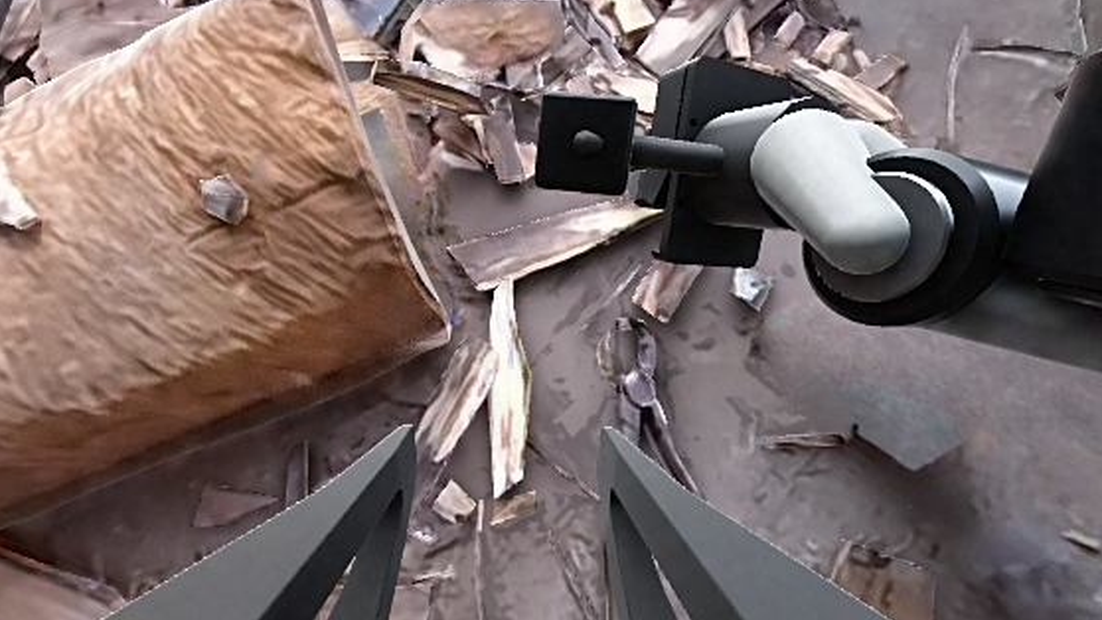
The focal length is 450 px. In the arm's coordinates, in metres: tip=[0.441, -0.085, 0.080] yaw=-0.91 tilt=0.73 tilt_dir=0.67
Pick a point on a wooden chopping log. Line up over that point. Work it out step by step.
Wooden chopping log: at (64, 378)
Going straight down, the gripper lands at: (510, 444)
Gap right in the picture ≈ -0.168 m
Gap up in the picture ≈ 0.023 m
Picture right, in the arm's axes = (cos(yaw), sin(yaw)) = (cos(-0.91), sin(-0.91)) = (0.614, -0.790)
Picture up, in the arm's axes = (-sin(yaw), cos(yaw)) = (0.790, 0.614)
Move = gap right * picture right + gap up * picture up = -0.168 * (0.614, -0.790) + 0.023 * (0.790, 0.614) = (-0.085, 0.147) m
Target = tip + move = (0.441, -0.085) + (-0.085, 0.147) = (0.356, 0.062) m
Length of the move = sqrt((-0.085)^2 + 0.147^2) = 0.170 m
Lined up before moving (within 0.02 m)? 0.170 >= 0.02, so no
